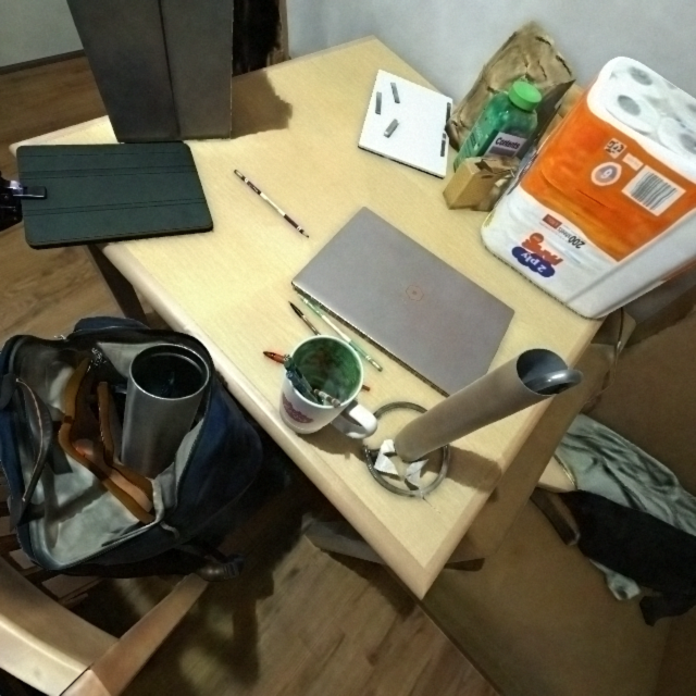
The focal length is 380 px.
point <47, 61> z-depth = 65.9 inches
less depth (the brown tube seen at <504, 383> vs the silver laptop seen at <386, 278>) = the brown tube
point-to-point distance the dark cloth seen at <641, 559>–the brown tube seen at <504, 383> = 33.5 inches
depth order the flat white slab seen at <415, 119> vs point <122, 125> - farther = the flat white slab seen at <415, 119>
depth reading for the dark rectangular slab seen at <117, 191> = 23.4 inches
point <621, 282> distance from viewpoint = 26.5 inches
